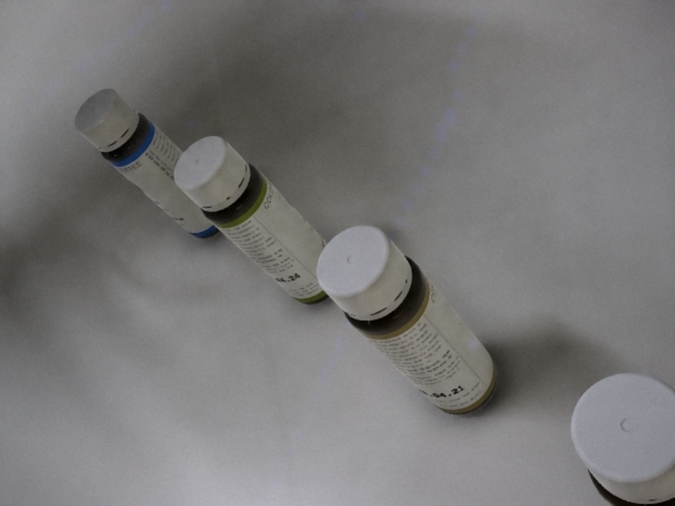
Would the white bottle at (x=418, y=330) be farther from the viewpoint than pixel (x=340, y=371)?
a: Yes
b: No
Answer: b
hey which is further back, pixel (x=563, y=359) or pixel (x=291, y=119)
a: pixel (x=291, y=119)
b: pixel (x=563, y=359)
Answer: a
Calculate the distance from the white bottle at (x=418, y=330) to pixel (x=291, y=119).
a: 32.5 centimeters
b: 11.0 centimeters
c: 18.9 centimeters
d: 56.0 centimeters
Answer: c
Tell me if pixel (x=458, y=490) is farther away than pixel (x=301, y=365).
a: No
b: Yes
Answer: a
distance from pixel (x=340, y=371) to pixel (x=301, y=365)? (in cm)
Answer: 1.8 centimeters
Depth estimate for pixel (x=468, y=123), please.
a: 54.0 centimeters
b: 31.6 centimeters
Answer: b
